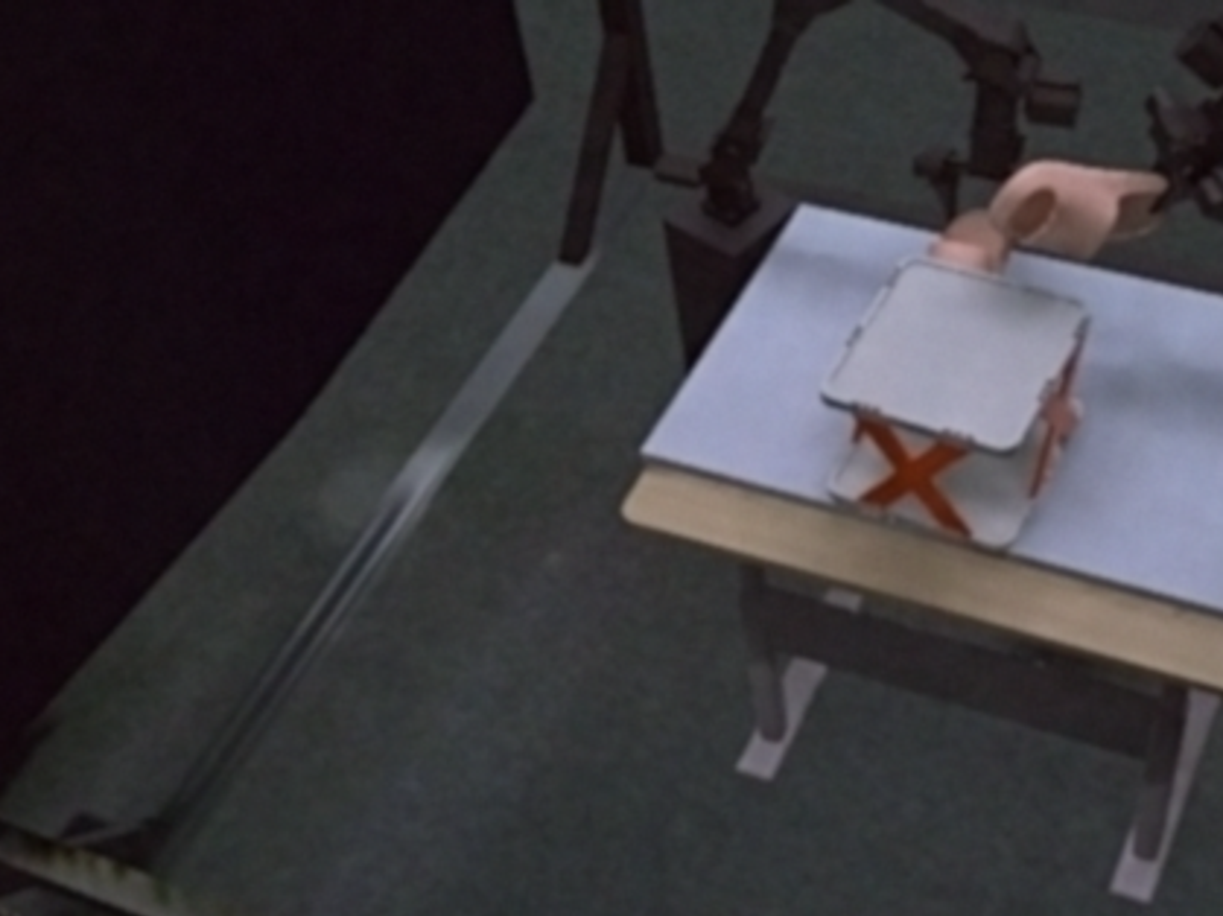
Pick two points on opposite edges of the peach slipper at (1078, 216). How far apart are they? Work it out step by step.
True size ≈ 10.0 cm
Edges: (1074, 259), (1084, 169)
Size in the image = √((1084 − 1074)² + (259 − 169)²) = 91 px
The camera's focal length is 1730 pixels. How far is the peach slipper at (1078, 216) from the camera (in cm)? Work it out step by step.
Depth = focal length × true size / size in the image = 1730 × 10.0 / 91 = 190.1 cm
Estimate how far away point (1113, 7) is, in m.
3.71
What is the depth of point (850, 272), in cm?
234.0
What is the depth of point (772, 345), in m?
2.27
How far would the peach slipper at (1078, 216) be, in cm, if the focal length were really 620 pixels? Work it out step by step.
Depth = focal length × true size / size in the image = 620 × 10.0 / 91 = 68.1 cm
